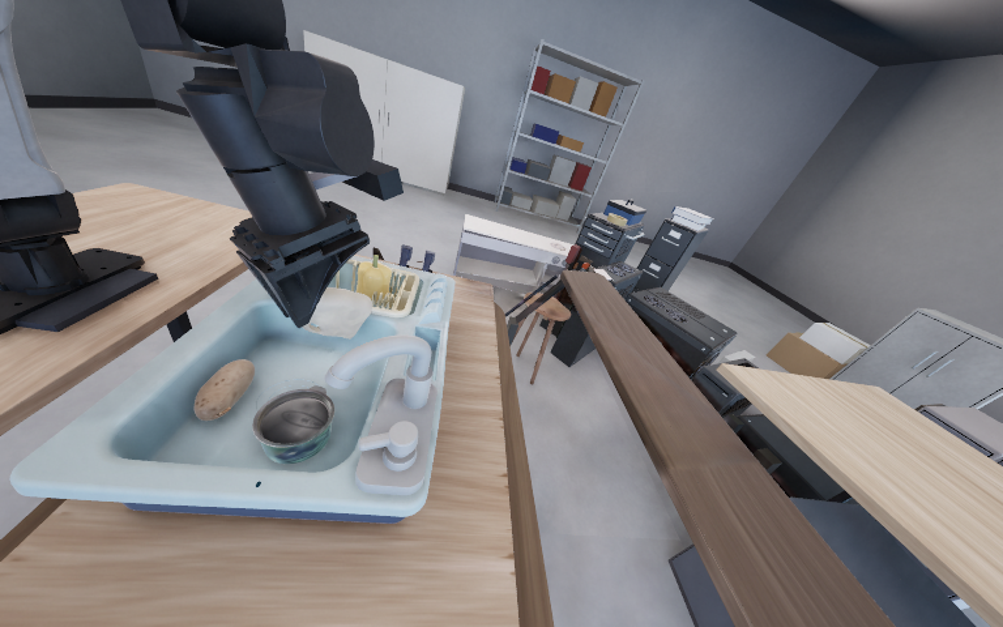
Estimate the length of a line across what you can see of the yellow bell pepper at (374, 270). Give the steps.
Physical span ≈ 6.2 cm
Endpoints: (373, 294), (376, 254)
Span in the image = √((376 - 373)² + (294 - 254)²) = 40 px
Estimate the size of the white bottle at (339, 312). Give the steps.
Physical span ≈ 6.0 cm
Endpoints: (326, 335), (353, 292)
Span in the image = √((353 - 326)² + (335 - 292)²) = 51 px
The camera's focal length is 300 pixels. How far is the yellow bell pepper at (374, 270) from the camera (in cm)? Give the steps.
Depth = focal length · physical span / span in the image = 300 · 6.2 / 40 = 46.5 cm
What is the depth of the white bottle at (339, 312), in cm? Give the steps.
Depth = focal length · physical span / span in the image = 300 · 6.0 / 51 = 35.3 cm
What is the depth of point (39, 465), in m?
0.196
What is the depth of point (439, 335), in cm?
42.6
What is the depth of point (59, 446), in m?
0.206
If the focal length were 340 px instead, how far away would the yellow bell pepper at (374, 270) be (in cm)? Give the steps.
Depth = focal length · physical span / span in the image = 340 · 6.2 / 40 = 52.7 cm
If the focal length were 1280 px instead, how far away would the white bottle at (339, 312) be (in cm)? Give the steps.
Depth = focal length · physical span / span in the image = 1280 · 6.0 / 51 = 150.6 cm
